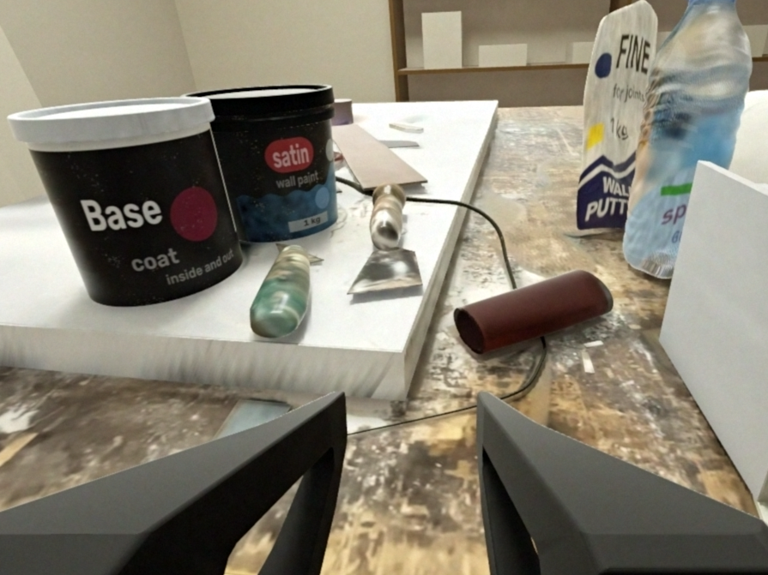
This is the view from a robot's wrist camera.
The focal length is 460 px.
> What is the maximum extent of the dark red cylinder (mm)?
110mm.
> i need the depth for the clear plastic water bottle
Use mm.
327mm.
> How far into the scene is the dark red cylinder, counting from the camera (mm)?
303mm.
